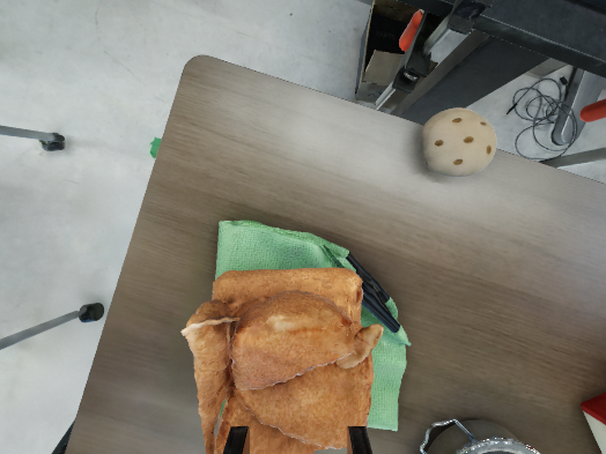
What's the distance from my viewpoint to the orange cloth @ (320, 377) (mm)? 176mm.
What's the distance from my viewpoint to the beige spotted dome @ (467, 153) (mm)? 212mm.
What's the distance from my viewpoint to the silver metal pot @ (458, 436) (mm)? 245mm.
